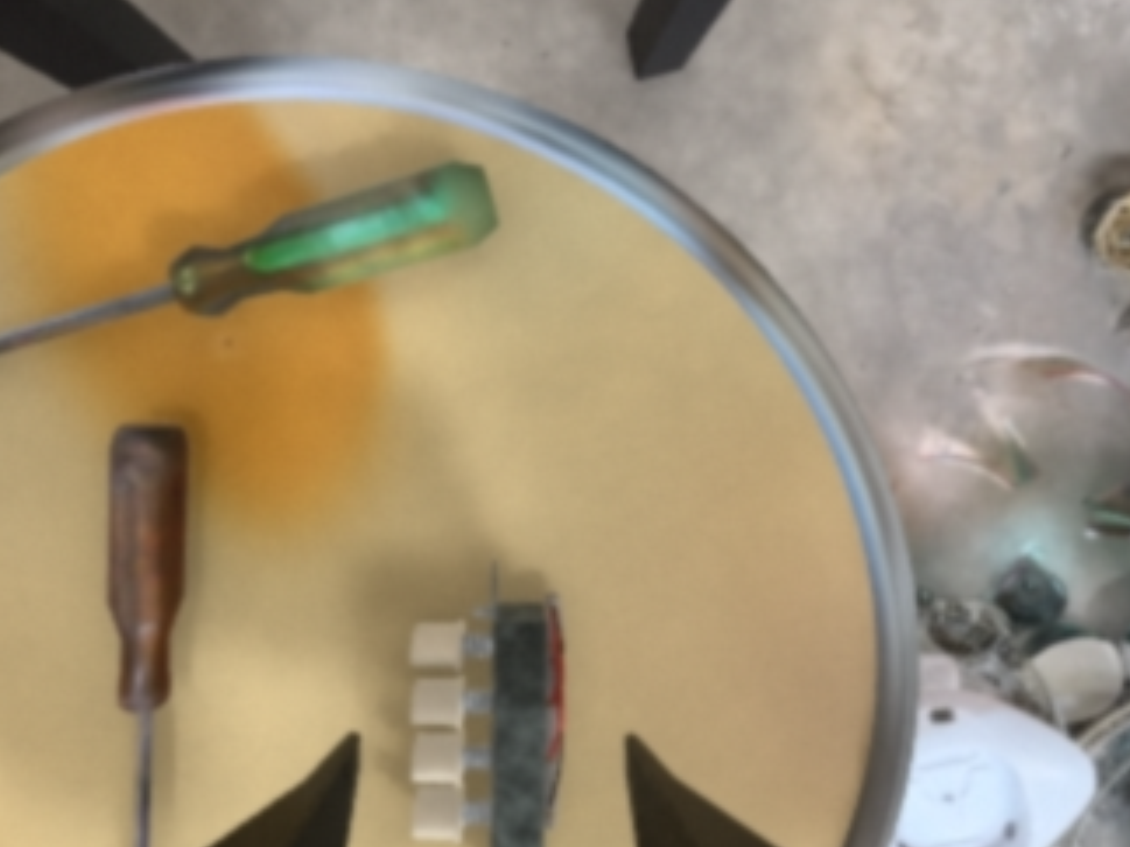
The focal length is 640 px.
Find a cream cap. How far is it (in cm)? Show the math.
Position in the image: (1079, 659)
Edges: (1046, 711), (1088, 627)
Size in the image = sqrt((1088 - 1046)^2 + (711 - 627)^2) = 94 px
Real size ≈ 11.0 cm
Depth = focal length * real size / size in the image = 640 * 11.0 / 94 = 74.9 cm
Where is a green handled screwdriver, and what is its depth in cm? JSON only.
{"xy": [411, 232], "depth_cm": 16.8}
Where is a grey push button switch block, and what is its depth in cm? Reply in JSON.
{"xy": [526, 670], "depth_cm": 18.7}
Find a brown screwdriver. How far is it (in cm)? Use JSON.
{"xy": [152, 537], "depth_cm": 18.1}
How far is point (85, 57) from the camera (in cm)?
41.2
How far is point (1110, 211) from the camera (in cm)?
70.5
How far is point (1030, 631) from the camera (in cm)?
77.3
